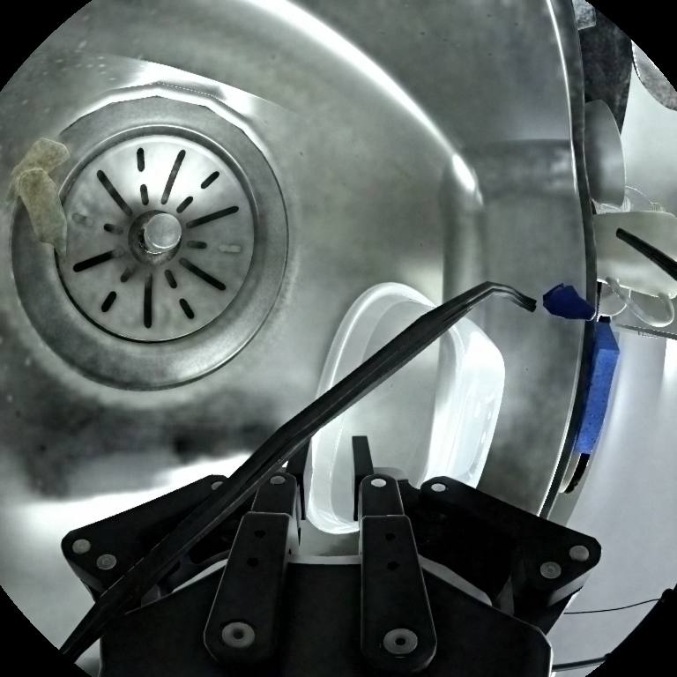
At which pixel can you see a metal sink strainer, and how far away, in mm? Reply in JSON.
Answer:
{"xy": [177, 201], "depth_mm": 100}

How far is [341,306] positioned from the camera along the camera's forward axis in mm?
153

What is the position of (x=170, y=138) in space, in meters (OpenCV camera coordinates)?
(-0.066, -0.079, 0.081)

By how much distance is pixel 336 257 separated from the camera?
0.483ft

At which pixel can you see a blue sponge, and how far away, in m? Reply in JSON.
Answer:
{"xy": [588, 436], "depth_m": 0.188}

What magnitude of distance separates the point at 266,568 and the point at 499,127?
0.282m

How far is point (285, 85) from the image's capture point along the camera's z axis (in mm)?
99

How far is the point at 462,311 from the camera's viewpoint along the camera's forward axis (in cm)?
5.7

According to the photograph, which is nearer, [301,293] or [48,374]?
[48,374]

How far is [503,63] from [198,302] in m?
0.214

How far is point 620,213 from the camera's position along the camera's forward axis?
0.171 m

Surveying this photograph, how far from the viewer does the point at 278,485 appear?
80 millimetres

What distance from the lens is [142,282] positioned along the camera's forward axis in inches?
3.73

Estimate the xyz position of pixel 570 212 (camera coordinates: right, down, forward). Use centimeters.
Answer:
(21.3, -11.5, 18.7)

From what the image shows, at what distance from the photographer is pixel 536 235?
214 millimetres

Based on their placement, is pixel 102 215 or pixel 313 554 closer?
pixel 102 215

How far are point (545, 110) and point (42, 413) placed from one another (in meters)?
0.314

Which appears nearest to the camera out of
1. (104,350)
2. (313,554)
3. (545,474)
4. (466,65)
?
(104,350)

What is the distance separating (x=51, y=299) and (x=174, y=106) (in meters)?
0.085
